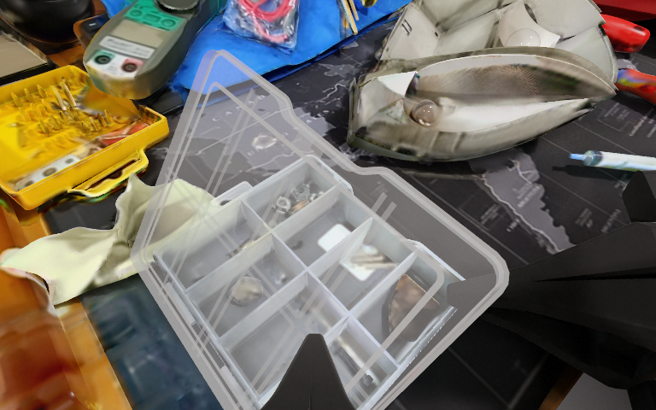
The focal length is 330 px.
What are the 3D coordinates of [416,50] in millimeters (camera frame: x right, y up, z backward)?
(73, 127, -275)

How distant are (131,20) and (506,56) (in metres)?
0.270

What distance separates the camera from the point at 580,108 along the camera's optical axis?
0.211 metres

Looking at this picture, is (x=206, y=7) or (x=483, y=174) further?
(x=206, y=7)

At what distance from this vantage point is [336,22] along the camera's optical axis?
0.337m

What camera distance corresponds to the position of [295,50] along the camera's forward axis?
31.8 cm

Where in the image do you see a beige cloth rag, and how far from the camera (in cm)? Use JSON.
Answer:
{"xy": [67, 270], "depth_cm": 17.9}

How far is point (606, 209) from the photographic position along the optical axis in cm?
23.1

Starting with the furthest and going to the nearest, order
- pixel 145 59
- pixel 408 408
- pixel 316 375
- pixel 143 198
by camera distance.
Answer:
pixel 145 59, pixel 143 198, pixel 408 408, pixel 316 375

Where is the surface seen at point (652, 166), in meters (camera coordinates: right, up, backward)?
(0.228, 0.027, -0.235)

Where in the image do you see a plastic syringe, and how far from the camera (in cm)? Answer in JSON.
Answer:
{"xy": [614, 161], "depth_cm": 23.7}

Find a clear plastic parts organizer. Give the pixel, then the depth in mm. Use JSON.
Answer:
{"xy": [232, 292], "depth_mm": 127}

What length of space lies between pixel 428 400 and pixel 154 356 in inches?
5.42

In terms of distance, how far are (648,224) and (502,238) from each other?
95 mm

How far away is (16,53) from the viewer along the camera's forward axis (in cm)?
31.1

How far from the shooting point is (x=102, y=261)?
17.7 cm

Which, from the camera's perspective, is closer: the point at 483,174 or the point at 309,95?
the point at 483,174

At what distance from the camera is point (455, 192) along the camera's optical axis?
237 millimetres

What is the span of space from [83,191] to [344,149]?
0.181 metres

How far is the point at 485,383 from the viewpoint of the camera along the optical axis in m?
0.166
